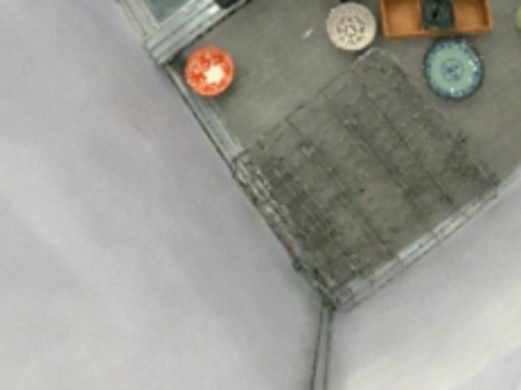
Estimate how far from the lens the white patterned bowl near 343,30 is. [cm] Answer: 104.8 cm.
Not the length, the width: how wide is the patterned plate near 454,64? [cm] Answer: Approximately 15.4 cm.
Please tell me the depth of the patterned plate near 454,64 as seen from the camera. [cm] Answer: 103.3 cm or so.
